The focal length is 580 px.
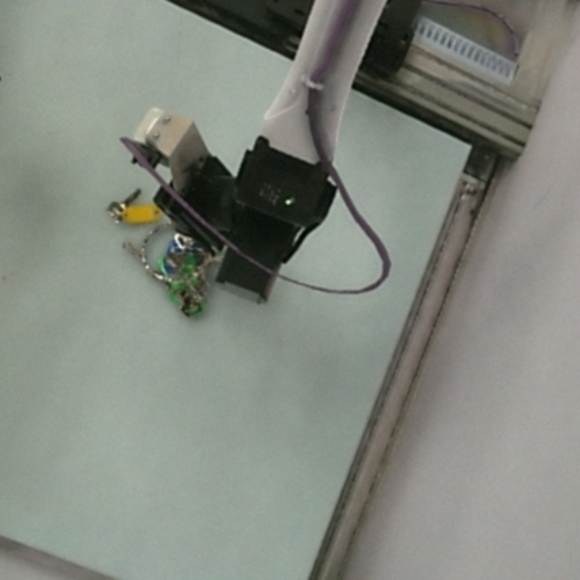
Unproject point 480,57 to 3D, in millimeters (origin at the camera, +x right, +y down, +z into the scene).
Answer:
(277, -337, 872)

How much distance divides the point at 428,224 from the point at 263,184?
382mm

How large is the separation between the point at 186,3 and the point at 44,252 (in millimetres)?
400

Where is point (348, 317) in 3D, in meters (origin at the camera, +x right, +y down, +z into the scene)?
(0.078, 0.037, 0.767)

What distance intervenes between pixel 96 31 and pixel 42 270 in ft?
1.064

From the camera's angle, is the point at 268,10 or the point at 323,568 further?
the point at 268,10

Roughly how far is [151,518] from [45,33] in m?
0.628

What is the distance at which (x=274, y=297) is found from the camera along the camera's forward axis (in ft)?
2.483

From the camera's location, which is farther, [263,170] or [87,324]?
[87,324]

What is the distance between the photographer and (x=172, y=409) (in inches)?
27.98

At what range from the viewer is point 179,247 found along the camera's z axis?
73.8 cm

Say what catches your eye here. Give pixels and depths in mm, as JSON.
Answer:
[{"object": "metal keyring", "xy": [217, 258], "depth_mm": 747}]

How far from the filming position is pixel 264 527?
27.58 inches

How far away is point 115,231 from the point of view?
0.742m

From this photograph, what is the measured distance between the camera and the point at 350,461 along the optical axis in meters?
0.732

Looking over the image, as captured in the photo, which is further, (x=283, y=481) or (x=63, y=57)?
(x=63, y=57)

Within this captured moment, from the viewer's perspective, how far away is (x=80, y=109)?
2.510ft

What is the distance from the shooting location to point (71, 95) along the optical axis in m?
0.766
